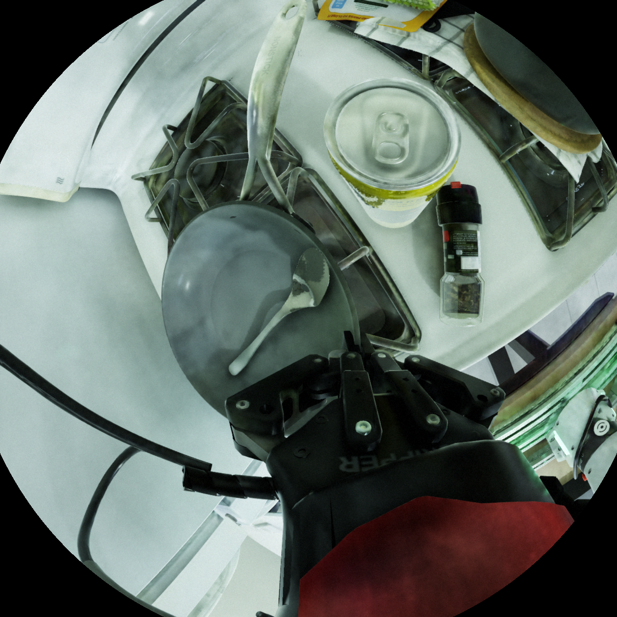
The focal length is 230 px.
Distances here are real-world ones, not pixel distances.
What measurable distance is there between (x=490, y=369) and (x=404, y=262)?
1.24 m

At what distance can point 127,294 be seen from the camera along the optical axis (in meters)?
0.30

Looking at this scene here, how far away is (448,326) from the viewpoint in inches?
8.15

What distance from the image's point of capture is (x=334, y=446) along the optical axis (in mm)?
67

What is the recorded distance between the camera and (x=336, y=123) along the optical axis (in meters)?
0.07

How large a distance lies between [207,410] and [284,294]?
0.26 metres

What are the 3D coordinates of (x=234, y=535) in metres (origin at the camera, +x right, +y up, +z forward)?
(-0.109, -0.332, 0.216)

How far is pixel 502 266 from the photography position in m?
0.17

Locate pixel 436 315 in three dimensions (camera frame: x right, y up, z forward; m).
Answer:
(0.127, -0.007, 0.209)

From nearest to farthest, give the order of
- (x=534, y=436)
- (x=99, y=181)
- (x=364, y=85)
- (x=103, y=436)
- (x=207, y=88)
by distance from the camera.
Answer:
1. (x=364, y=85)
2. (x=103, y=436)
3. (x=207, y=88)
4. (x=99, y=181)
5. (x=534, y=436)

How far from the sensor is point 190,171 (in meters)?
0.22

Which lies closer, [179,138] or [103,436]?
[103,436]

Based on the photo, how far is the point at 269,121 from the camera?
4.30 inches

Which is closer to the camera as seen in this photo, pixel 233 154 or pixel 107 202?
pixel 233 154

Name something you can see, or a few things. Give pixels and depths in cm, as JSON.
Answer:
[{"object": "tall yellow can", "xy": [408, 141], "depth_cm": 6.5}, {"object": "stove burner grate", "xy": [199, 140], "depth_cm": 20.5}, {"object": "spoon", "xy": [310, 272], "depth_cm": 17.5}, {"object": "jar", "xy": [466, 248], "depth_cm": 15.3}]

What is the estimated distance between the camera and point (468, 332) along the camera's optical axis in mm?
199

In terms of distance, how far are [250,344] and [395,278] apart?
0.16 metres

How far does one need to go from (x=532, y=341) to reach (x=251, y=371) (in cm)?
68.6
